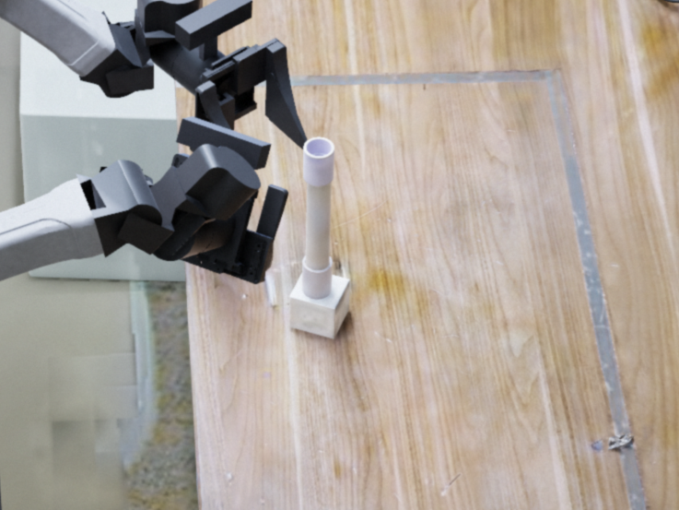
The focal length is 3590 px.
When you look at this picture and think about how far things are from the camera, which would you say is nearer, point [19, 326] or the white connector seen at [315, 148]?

The white connector seen at [315, 148]

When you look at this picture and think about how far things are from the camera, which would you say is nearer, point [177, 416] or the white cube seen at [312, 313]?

The white cube seen at [312, 313]

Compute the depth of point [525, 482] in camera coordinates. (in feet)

12.8 feet

